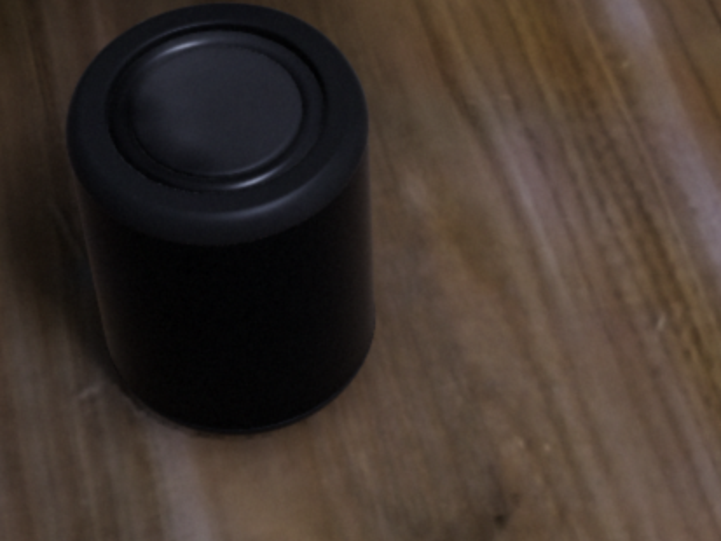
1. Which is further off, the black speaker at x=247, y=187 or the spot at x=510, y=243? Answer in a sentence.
From the camera's viewpoint, the farther of the black speaker at x=247, y=187 and the spot at x=510, y=243 is the spot at x=510, y=243.
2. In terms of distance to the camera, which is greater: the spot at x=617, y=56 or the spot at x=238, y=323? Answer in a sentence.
Of the spot at x=617, y=56 and the spot at x=238, y=323, the more remote from the camera is the spot at x=617, y=56.
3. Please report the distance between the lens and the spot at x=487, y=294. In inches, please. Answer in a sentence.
In camera coordinates, the spot at x=487, y=294 has a depth of 25.8 in.
